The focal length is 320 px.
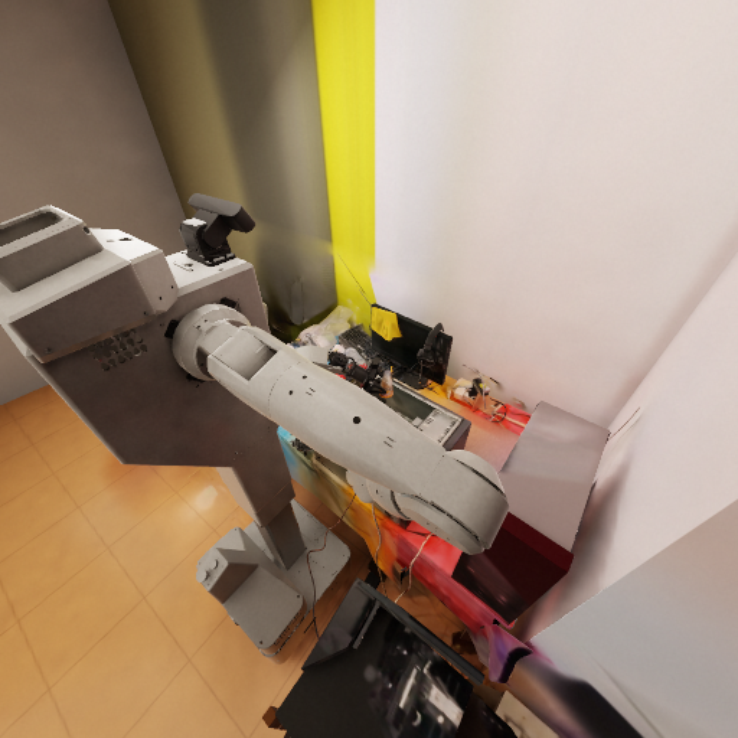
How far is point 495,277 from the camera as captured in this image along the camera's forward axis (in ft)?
4.516

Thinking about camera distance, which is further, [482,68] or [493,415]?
[493,415]

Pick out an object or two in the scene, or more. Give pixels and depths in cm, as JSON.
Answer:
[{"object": "large box", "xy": [557, 474], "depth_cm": 79.7}, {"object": "large plastic bag", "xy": [333, 322], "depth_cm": 190.5}, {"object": "black monitor", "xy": [408, 338], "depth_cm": 154.9}]

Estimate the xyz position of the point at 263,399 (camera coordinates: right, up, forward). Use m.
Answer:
(-0.163, -0.048, 0.496)

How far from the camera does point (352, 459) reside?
411 millimetres

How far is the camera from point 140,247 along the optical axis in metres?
0.530

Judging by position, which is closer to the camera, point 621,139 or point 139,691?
point 621,139

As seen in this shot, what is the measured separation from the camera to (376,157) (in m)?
1.458

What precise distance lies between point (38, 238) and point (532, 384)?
164.3 centimetres

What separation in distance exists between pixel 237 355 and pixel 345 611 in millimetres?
913

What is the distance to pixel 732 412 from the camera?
503 millimetres

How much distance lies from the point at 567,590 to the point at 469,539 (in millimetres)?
724

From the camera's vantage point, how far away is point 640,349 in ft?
3.796

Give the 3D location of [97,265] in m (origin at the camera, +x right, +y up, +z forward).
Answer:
(-0.386, 0.146, 0.459)

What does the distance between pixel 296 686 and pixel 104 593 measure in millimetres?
1338

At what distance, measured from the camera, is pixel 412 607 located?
156.4cm

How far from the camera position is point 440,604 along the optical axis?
1.571 meters

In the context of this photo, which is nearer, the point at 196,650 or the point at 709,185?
the point at 709,185
